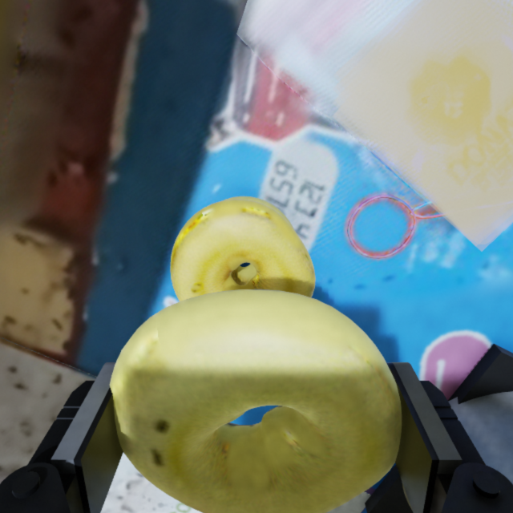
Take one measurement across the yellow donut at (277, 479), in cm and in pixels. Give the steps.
True span ≈ 7.5 cm
Edge pixels: (116, 429), (397, 387)
Apparent span = √((397 − 116)² + (429 − 387)²) = 284 px
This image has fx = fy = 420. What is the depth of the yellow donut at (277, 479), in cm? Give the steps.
Distance from the camera = focal length × true span / apparent span = 420 × 7.5 / 284 = 11.1 cm
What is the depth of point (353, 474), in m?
0.113
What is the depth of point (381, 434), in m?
0.108
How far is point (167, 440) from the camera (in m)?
0.111
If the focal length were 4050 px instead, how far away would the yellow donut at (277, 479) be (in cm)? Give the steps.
Distance from the camera = focal length × true span / apparent span = 4050 × 7.5 / 284 = 107.0 cm
